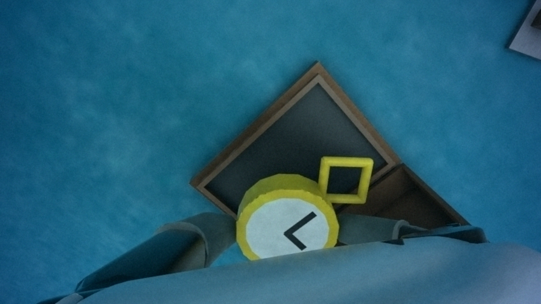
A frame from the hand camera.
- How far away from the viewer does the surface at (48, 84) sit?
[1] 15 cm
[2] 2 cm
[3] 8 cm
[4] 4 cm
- 1
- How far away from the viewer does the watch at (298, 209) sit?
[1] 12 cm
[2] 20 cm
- 1
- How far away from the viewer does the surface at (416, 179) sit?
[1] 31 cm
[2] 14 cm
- 2
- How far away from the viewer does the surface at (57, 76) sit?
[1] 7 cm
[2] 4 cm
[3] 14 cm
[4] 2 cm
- 3
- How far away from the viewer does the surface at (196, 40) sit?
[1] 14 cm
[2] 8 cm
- 1
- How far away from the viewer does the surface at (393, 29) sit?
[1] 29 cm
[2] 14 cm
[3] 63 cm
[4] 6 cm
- 2
